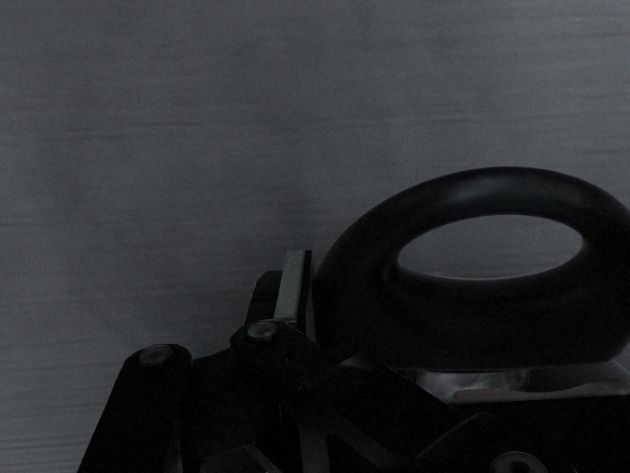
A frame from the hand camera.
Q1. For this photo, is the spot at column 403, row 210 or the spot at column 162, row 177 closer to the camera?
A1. The spot at column 403, row 210

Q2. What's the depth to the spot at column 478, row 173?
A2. 4.6 inches

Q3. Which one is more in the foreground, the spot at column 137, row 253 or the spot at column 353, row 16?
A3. The spot at column 353, row 16

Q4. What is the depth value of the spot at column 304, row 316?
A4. 4.8 inches

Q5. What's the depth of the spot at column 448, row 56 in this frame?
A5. 8.4 inches

